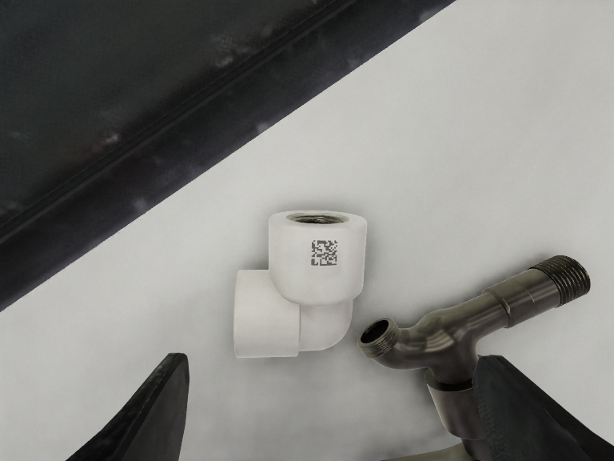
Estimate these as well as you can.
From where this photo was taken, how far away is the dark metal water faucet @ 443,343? 145 mm
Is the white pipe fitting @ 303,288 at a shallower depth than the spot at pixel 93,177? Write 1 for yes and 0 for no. 1
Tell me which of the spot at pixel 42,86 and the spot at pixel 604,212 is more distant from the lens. The spot at pixel 604,212
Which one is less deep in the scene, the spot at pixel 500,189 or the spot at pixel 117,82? The spot at pixel 117,82
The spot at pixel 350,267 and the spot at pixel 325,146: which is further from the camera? The spot at pixel 325,146
